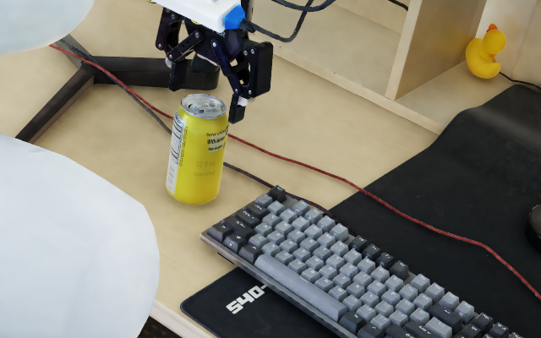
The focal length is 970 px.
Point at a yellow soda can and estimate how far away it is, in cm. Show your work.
Position in the image: (187, 170)
Edge pixels: (188, 204), (205, 94)
Apparent size = sqrt((205 - 188)^2 + (204 - 94)^2) = 111 px
Physical size: about 13.3 cm
Distance = focal length * physical size / apparent size = 970 * 13.3 / 111 = 116.2 cm
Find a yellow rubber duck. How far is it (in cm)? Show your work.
Position in the image: (483, 63)
Edge pixels: (478, 76), (491, 23)
Apparent size = sqrt((491 - 478)^2 + (76 - 23)^2) = 55 px
Physical size: about 8.7 cm
Distance = focal length * physical size / apparent size = 970 * 8.7 / 55 = 153.4 cm
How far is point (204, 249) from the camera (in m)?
1.113
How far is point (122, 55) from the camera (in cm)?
147.7
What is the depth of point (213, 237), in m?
1.100
